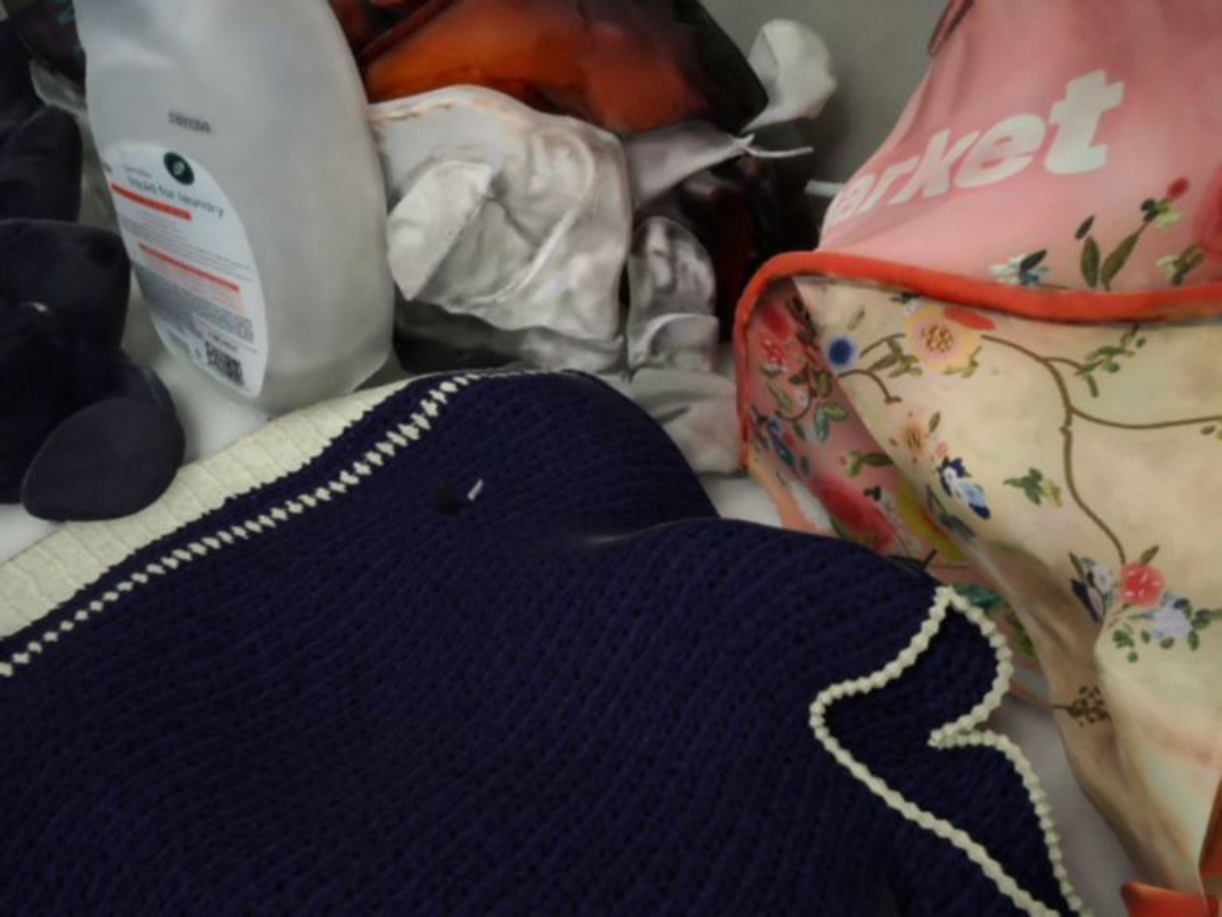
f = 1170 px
Edge to edge, how wide is the white crumpled cloth at pixel (503, 210) (centimeters)?
Answer: 13.7 cm.
